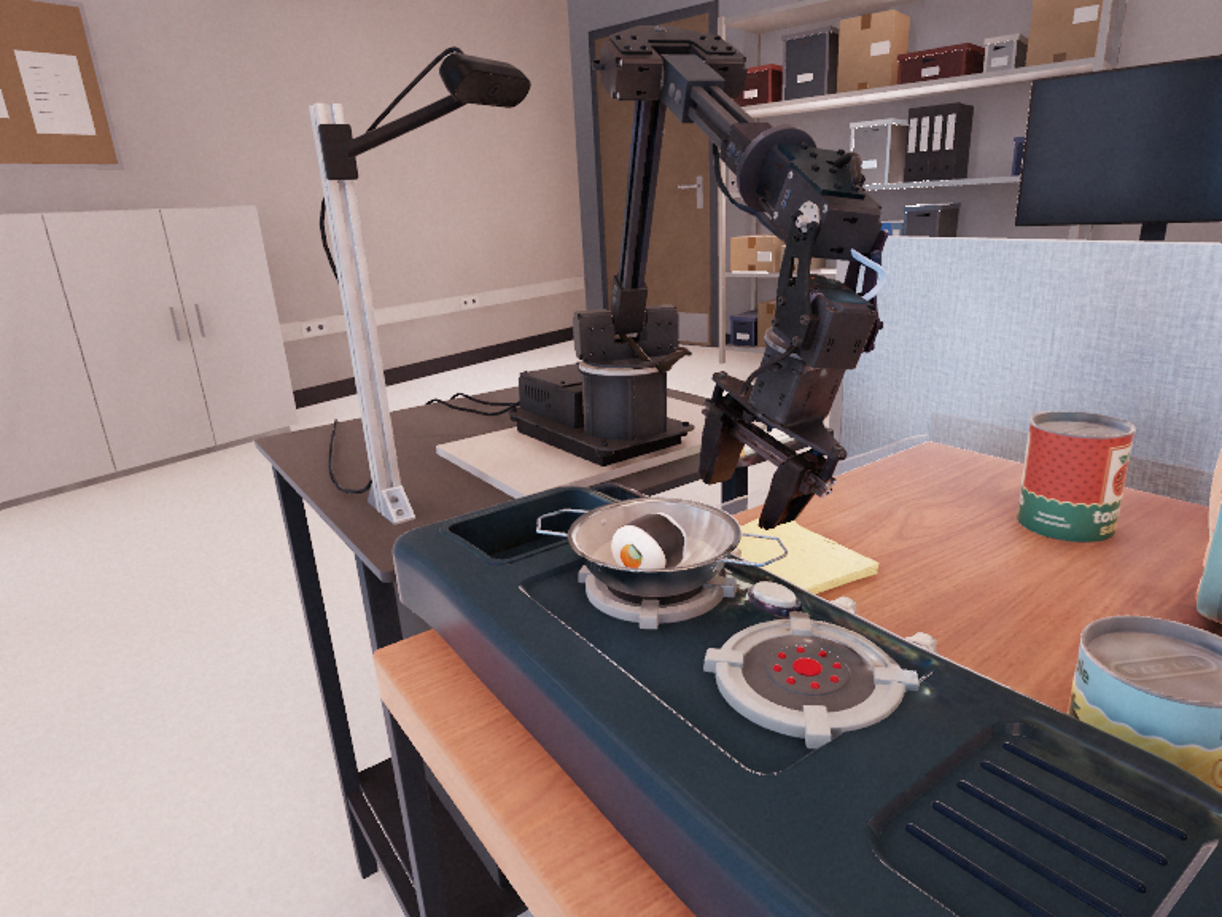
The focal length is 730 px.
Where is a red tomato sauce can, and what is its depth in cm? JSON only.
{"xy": [1078, 473], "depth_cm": 51.9}
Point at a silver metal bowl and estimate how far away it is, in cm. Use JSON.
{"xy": [708, 529], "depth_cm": 43.8}
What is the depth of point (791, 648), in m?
0.347
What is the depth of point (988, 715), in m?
0.299
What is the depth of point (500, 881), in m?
0.897
